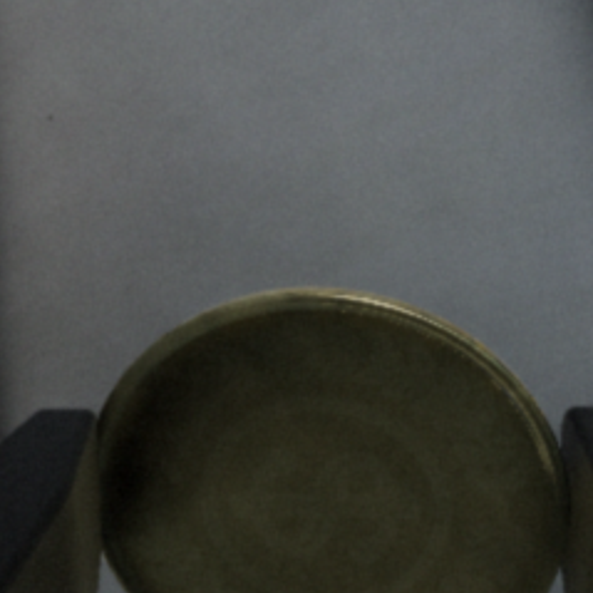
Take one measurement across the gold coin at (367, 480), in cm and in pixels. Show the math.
Real span ~ 3.2 cm
Edges: (99, 480), (567, 480)
Apparent span = 567 - 99 = 468 px
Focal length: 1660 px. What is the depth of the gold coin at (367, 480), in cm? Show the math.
Distance = focal length * real span / apparent span = 1660 * 3.2 / 468 = 11.4 cm
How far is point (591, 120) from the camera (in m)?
0.22
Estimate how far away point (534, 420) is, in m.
0.11
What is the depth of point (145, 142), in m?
0.30
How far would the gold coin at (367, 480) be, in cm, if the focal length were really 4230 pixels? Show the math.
Distance = focal length * real span / apparent span = 4230 * 3.2 / 468 = 28.9 cm
